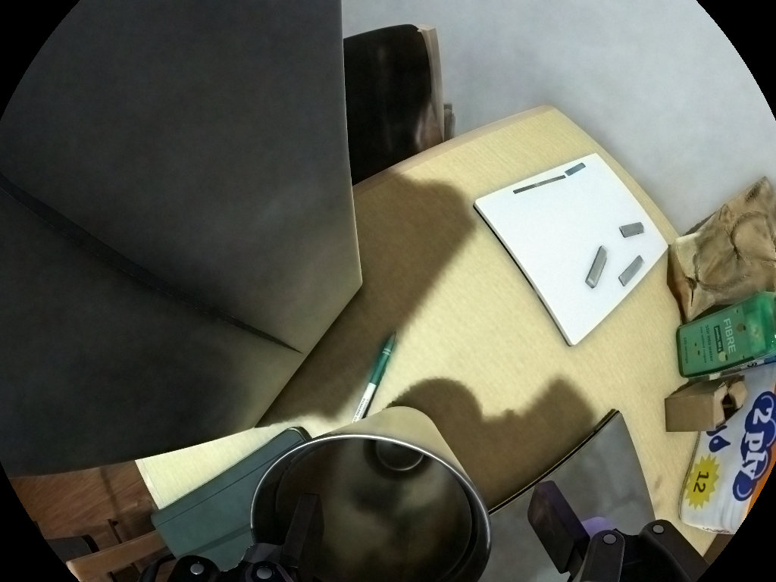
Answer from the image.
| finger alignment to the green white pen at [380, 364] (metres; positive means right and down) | [-0.024, -0.016] |
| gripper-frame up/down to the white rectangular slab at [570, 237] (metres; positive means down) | -0.150 |
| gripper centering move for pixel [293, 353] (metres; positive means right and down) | [-0.096, -0.033] |
